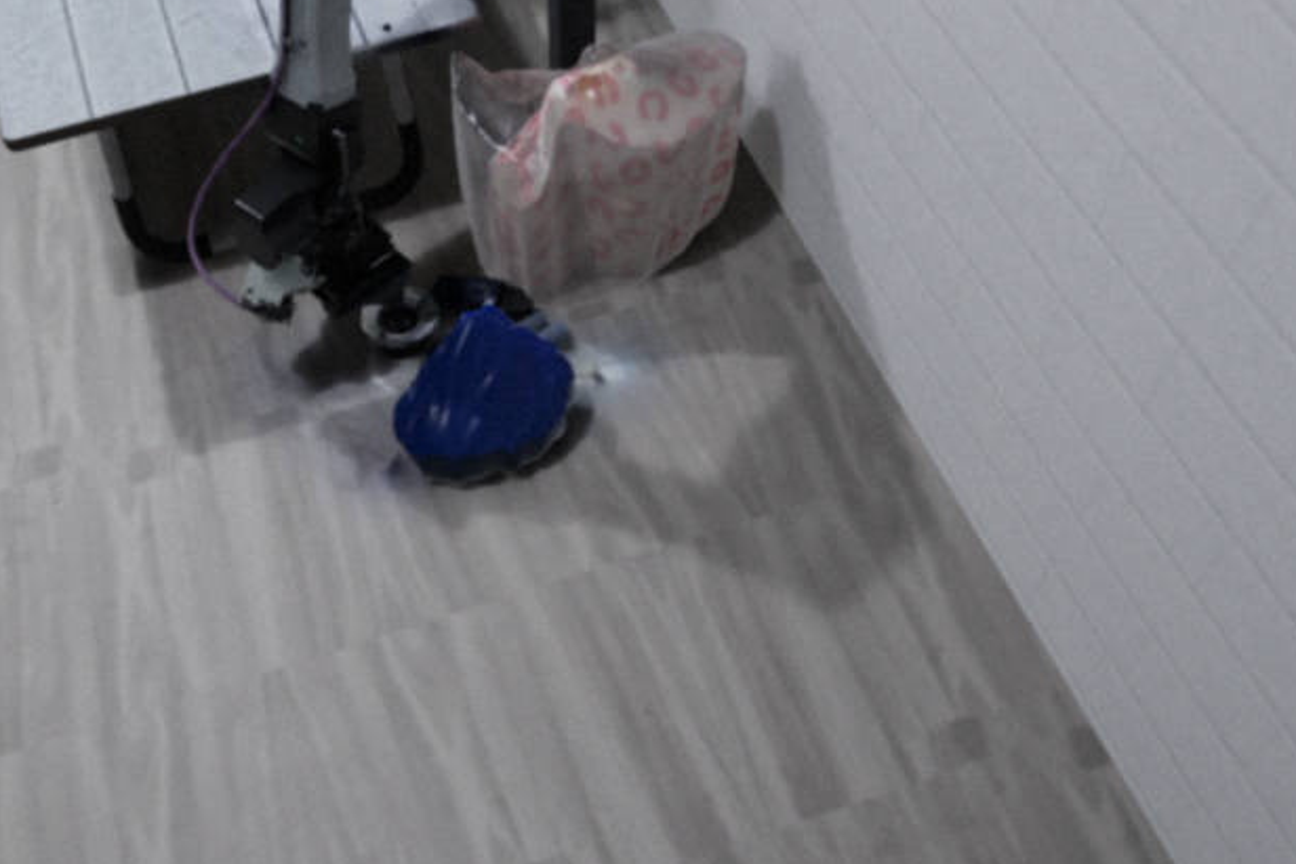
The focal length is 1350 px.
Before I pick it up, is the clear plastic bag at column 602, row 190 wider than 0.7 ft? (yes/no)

yes

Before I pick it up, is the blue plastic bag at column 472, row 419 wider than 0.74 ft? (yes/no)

no

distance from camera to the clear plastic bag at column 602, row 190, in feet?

The depth of the clear plastic bag at column 602, row 190 is 4.4 ft.

